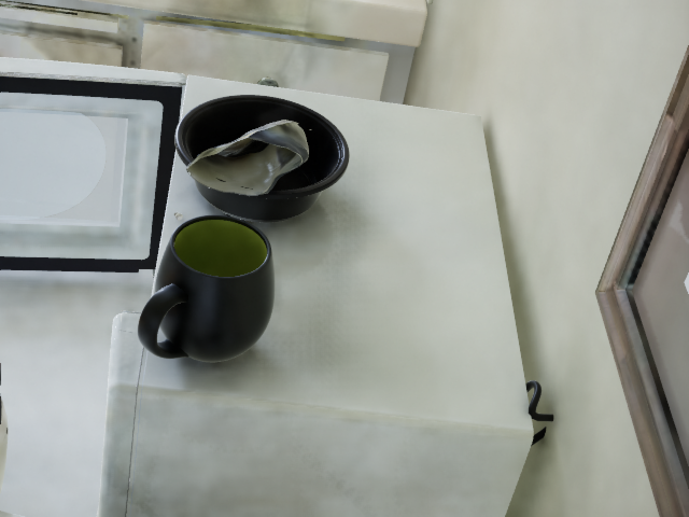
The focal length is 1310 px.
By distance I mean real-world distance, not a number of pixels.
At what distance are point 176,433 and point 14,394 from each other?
43.1cm

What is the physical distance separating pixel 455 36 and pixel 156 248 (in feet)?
1.67

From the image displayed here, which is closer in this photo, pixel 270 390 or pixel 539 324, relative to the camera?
pixel 270 390

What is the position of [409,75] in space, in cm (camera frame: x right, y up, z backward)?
(10.7, 29.9, -215.2)

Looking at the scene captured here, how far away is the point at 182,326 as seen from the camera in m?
1.12

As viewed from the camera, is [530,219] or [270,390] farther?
[530,219]

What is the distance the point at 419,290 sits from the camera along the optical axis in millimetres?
1296

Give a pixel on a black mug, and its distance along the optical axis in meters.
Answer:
(234, 266), 1.195 meters

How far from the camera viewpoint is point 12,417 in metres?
1.49

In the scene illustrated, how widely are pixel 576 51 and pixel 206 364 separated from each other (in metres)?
0.45

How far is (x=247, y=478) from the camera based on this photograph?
3.919 feet

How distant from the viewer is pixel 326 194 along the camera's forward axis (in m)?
1.39

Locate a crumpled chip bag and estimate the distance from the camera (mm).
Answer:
(273, 152), 1344 mm

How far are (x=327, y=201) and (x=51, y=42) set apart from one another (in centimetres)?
83.9

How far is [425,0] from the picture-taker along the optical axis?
207.4 centimetres

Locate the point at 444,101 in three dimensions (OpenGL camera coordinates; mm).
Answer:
(140, 220, -1844)

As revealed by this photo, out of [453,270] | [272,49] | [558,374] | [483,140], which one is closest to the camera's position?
[558,374]

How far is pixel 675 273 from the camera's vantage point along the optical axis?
3.044 ft

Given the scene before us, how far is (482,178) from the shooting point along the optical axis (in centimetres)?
146.7
